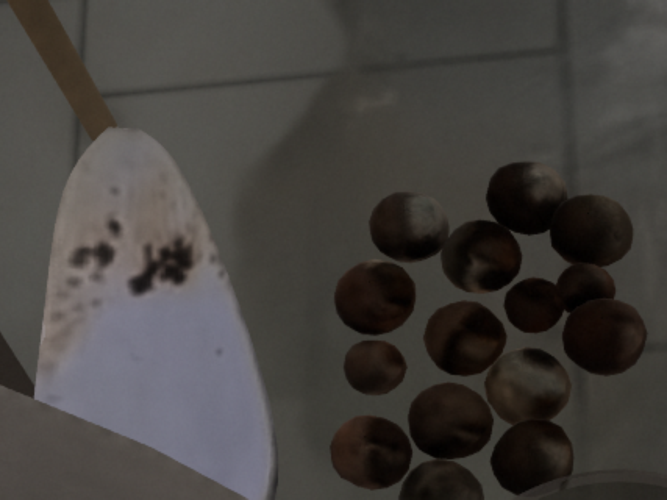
the surface at (163,424) camera depth - 78.1cm.
distance from camera to the clay pebble at (363,288) - 76.9cm.
estimated 3D distance, the surface at (142,330) to the surface at (163,424) - 3.2cm.
the surface at (142,330) depth estimate - 79.7cm.
the surface at (128,394) distance to camera - 78.7cm.
the clay pebble at (363,288) distance from the surface at (128,394) - 7.7cm.
